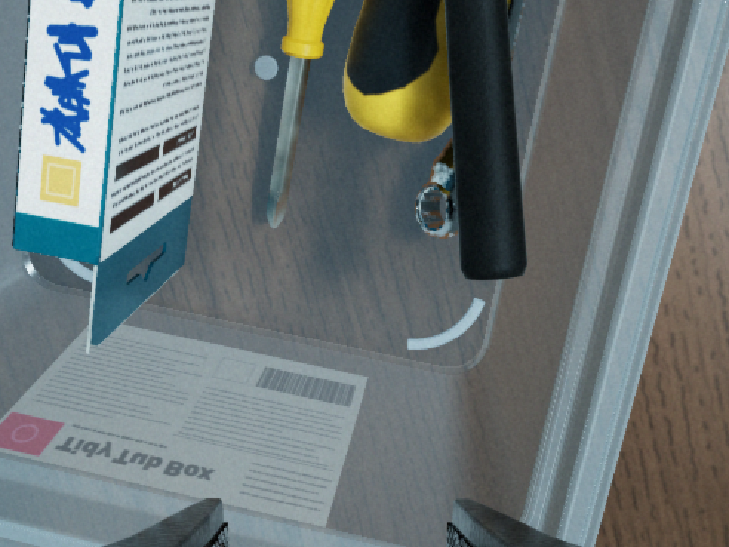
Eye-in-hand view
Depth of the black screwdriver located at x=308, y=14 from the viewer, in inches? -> approximately 10.6 inches
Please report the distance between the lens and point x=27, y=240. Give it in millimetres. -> approximately 225 millimetres
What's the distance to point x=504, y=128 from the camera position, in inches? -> approximately 9.1 inches
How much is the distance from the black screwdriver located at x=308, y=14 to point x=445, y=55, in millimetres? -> approximately 42 millimetres
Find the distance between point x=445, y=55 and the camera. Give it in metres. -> approximately 0.252 metres
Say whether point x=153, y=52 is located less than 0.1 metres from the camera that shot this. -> no
